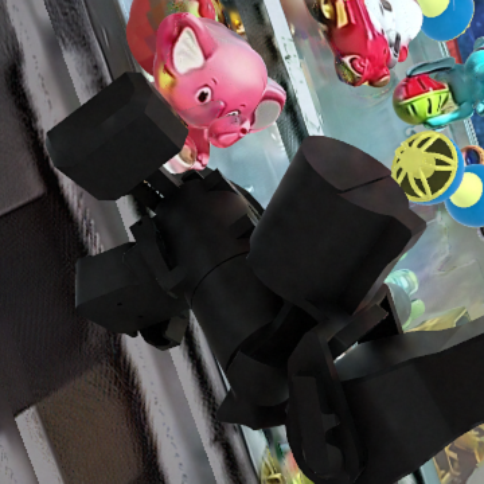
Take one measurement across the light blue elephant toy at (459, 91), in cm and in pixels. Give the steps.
Real size: about 5.8 cm
Edge pixels: (449, 56), (467, 119)
Apparent size = sqrt((467 - 449)^2 + (119 - 56)^2) = 66 px
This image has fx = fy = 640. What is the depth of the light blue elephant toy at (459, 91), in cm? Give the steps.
Depth = focal length * real size / apparent size = 640 * 5.8 / 66 = 56.2 cm
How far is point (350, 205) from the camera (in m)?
0.266
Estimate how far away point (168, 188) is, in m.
0.359
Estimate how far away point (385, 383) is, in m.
0.276
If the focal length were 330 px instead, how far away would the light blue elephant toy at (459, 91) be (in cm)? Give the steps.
Depth = focal length * real size / apparent size = 330 * 5.8 / 66 = 29.0 cm
